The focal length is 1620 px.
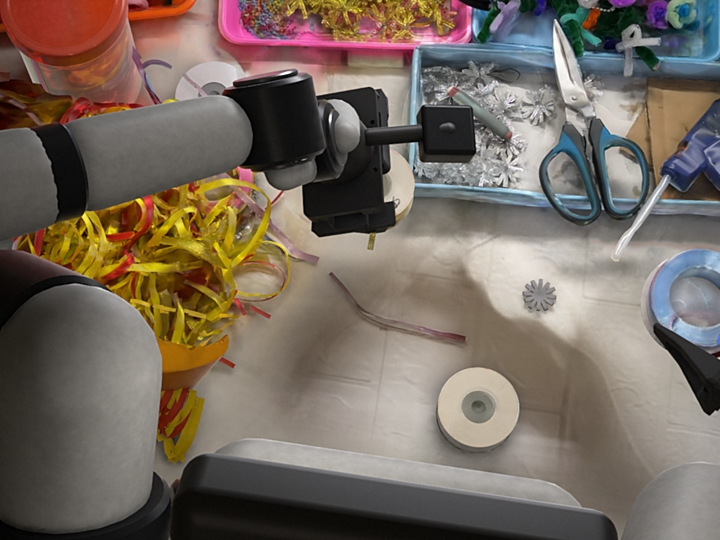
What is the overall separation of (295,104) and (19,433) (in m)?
0.42

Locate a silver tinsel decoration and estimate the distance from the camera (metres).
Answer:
(539, 114), 1.466 metres

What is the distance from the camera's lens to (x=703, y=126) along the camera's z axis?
1.43m

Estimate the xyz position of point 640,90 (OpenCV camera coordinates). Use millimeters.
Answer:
(257, -165, 1485)

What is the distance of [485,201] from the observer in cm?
144.1

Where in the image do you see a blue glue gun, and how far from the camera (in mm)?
[705,151], 1423 mm

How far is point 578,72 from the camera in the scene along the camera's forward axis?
1.45m

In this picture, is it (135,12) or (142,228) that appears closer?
(142,228)

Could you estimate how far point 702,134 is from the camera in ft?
4.69

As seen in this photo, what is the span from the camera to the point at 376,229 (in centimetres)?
134.1

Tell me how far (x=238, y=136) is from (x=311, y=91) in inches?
2.49

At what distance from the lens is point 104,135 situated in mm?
1044

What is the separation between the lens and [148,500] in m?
0.79

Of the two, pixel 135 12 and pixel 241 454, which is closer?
pixel 241 454

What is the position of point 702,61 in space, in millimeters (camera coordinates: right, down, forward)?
(309, -188, 1459)

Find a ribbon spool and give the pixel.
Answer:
(476, 410)

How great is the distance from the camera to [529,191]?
4.759ft

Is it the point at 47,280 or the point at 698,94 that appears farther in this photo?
the point at 698,94

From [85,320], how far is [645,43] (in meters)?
0.83

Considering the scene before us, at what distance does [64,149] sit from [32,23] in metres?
0.32
